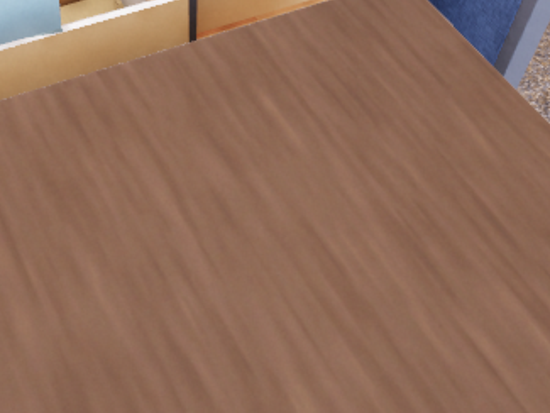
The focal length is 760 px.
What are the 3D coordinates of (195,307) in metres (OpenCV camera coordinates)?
(-0.060, 0.076, 0.571)

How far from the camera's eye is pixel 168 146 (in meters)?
0.664

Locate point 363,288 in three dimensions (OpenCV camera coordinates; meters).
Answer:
(0.069, 0.064, 0.595)

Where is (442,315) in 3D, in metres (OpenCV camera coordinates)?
(0.129, 0.084, 0.587)

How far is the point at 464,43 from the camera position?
78.1 centimetres

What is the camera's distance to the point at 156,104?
693mm

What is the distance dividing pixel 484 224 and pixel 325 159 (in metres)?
0.146

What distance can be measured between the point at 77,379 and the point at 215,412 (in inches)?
3.94

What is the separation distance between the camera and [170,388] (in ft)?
1.741

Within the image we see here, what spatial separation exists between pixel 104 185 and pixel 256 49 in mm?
217

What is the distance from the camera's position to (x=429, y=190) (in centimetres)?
66.1

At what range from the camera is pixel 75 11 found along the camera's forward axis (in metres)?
1.115

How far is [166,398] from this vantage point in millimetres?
526

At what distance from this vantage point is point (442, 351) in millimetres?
568

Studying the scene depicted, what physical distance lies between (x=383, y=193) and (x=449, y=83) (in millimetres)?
159

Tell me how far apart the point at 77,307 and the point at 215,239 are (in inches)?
4.76

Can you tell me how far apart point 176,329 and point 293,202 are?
0.152 meters

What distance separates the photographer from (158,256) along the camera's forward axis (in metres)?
0.595
